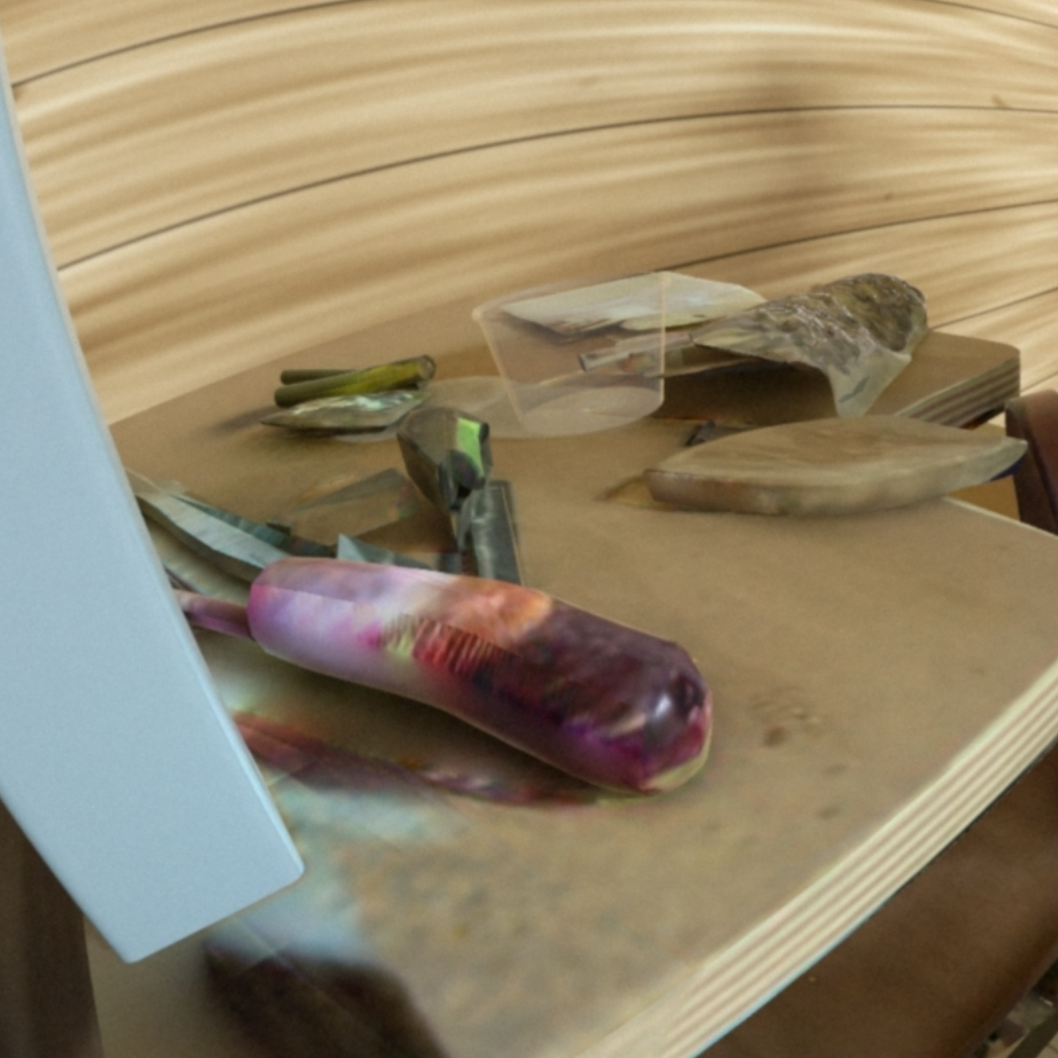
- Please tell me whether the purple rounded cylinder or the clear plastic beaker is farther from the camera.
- The clear plastic beaker
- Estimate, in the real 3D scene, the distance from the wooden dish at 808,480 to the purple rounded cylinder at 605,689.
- 9.9 centimetres
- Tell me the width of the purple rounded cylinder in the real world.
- 2.4 centimetres
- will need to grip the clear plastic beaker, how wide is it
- 5.9 centimetres
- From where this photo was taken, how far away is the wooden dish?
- 19.5 centimetres
